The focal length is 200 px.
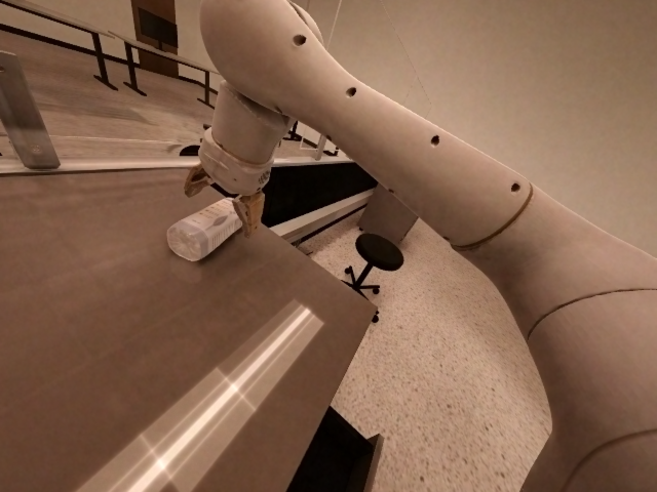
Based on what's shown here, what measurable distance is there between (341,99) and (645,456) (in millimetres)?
254

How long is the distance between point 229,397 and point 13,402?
0.171 m

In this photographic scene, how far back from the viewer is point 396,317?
5.279 ft

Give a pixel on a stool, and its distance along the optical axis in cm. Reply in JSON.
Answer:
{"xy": [380, 258], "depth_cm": 121.6}

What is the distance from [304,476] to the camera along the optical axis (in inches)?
20.94

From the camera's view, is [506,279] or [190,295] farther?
[190,295]

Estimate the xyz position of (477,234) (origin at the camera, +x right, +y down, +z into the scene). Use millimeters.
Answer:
(140, -11, 189)

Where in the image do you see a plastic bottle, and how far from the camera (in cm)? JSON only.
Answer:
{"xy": [192, 233], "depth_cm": 31.6}

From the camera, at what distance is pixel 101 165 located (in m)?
0.444

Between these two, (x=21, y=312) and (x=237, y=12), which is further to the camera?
(x=21, y=312)

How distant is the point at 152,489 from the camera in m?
0.164

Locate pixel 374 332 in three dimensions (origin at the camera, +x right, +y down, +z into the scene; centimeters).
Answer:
(32.0, 60.7, 141.6)

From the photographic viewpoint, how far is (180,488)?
169 millimetres

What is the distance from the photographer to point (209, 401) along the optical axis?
217 millimetres

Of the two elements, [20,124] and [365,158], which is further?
[20,124]

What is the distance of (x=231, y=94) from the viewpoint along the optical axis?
20.6 centimetres

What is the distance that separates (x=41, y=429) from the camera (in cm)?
16.8

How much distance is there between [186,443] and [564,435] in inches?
11.43

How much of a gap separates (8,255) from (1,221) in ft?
0.256
